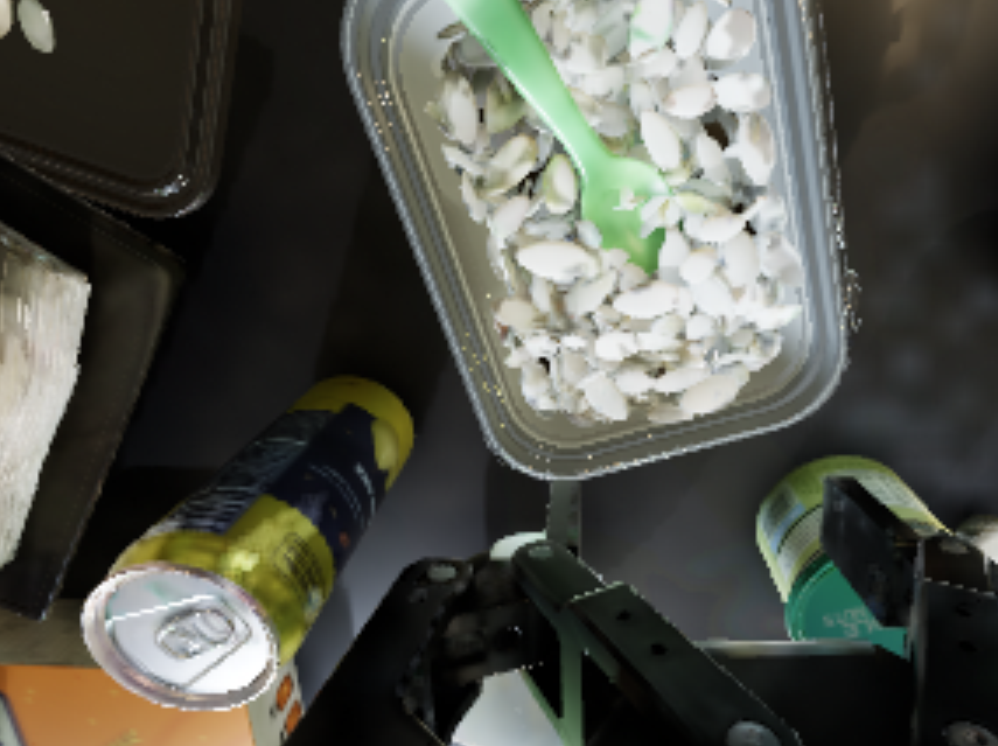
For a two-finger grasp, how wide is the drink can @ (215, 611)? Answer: about 5.7 centimeters
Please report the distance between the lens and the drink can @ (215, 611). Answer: about 16.5 centimeters
